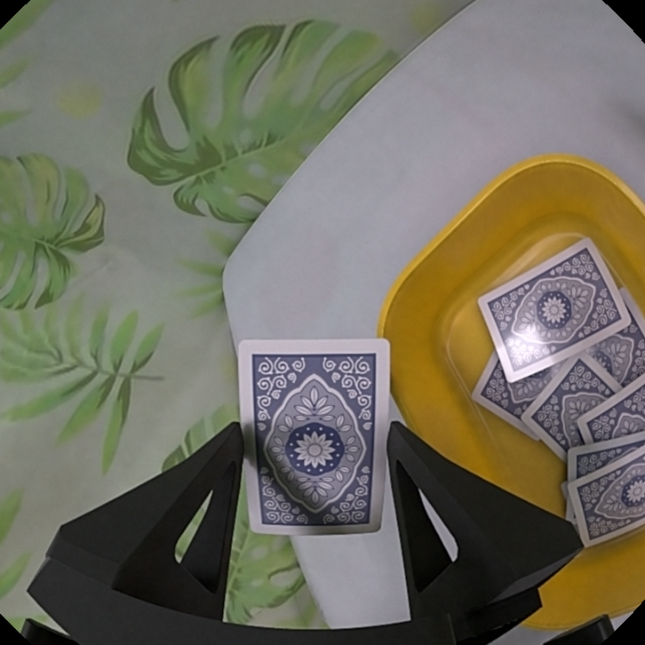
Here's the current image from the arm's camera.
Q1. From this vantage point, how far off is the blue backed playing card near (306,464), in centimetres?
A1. 10.7 centimetres

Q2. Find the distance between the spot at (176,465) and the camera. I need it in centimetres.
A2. 6.5 centimetres

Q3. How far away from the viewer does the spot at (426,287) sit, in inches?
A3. 6.7 inches

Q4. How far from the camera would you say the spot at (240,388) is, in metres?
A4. 0.108 metres

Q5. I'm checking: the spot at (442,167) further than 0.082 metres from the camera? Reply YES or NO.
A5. YES

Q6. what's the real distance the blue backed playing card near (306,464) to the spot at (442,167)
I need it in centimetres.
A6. 22.1 centimetres

